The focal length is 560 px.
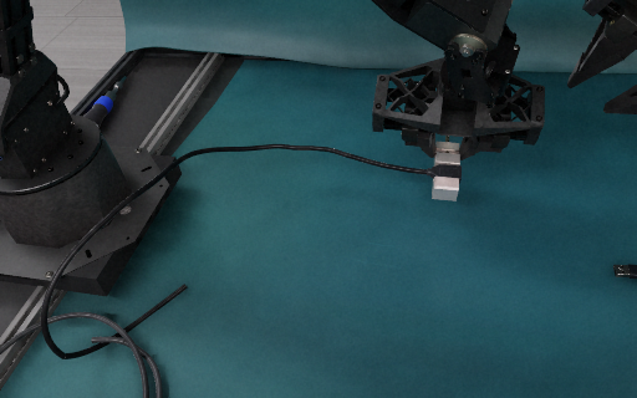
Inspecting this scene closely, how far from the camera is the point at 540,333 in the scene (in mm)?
490

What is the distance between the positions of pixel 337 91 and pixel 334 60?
0.229 ft

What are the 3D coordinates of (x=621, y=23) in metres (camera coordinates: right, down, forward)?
(0.219, -0.127, 0.407)

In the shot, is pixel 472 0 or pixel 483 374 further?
pixel 483 374

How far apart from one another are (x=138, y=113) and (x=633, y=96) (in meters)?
0.634

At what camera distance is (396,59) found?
82.4 centimetres

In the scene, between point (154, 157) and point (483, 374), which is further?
point (154, 157)

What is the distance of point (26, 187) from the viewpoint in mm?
528

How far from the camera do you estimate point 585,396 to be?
1.465 feet

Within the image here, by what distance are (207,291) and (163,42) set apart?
19.61 inches

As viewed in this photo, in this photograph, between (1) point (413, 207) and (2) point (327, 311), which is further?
(1) point (413, 207)

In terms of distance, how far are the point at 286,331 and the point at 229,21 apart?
0.539 meters

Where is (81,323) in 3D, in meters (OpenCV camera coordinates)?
(-0.234, 0.123, 0.556)

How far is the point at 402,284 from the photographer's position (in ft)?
1.791

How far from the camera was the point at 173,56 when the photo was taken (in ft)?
3.052

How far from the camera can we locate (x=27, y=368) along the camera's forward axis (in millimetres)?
525

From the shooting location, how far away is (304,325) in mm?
525
